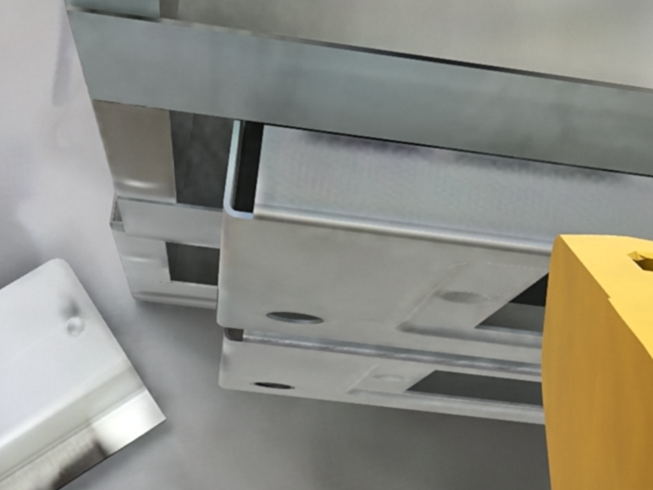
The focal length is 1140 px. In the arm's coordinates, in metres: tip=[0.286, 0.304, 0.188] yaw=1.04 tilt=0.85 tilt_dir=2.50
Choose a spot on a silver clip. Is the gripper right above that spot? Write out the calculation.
Silver clip: at (14, 397)
Spot straight below the gripper: (206, 463)
Error right in the image ≈ -0.059 m
Error up in the image ≈ 0.019 m
Image right, in the arm's axes = (cos(yaw), sin(yaw)) = (cos(1.04), sin(1.04)) = (0.506, 0.862)
Image up, in the arm's axes = (-sin(yaw), cos(yaw)) = (-0.862, 0.506)
Move = error right · image right + error up · image up = -0.059 · (0.506, 0.862) + 0.019 · (-0.862, 0.506) = (-0.046, -0.041) m
Goal = tip + move = (0.286, 0.304) + (-0.046, -0.041) = (0.240, 0.263) m
Distance to move = √((-0.046)² + (-0.041)²) = 0.062 m
Lined up (within 0.02 m)? 0.062 ≥ 0.02, so no
